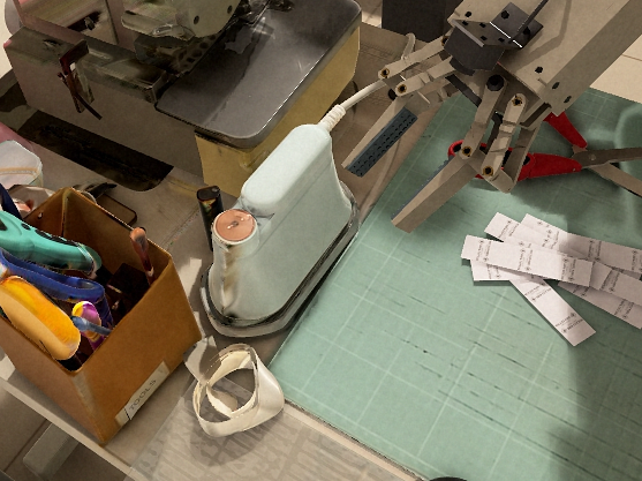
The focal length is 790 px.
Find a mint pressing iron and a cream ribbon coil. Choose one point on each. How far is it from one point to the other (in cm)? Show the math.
Mint pressing iron: at (282, 192), depth: about 63.2 cm
Cream ribbon coil: at (264, 400), depth: about 61.5 cm
Gap in the image plane: about 16.1 cm
Depth gap = 63.2 - 61.5 = 1.7 cm
Straight-line distance = sqrt(gap in the image plane^2 + depth gap^2) = sqrt(16.1^2 + 1.7^2) = 16.2 cm
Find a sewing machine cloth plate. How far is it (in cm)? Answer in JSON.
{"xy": [296, 39], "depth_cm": 78.0}
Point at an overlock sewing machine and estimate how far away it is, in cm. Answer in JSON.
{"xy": [102, 20], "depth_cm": 74.9}
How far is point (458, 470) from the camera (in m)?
0.58
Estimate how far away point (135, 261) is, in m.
0.65
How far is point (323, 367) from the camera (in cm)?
64.9
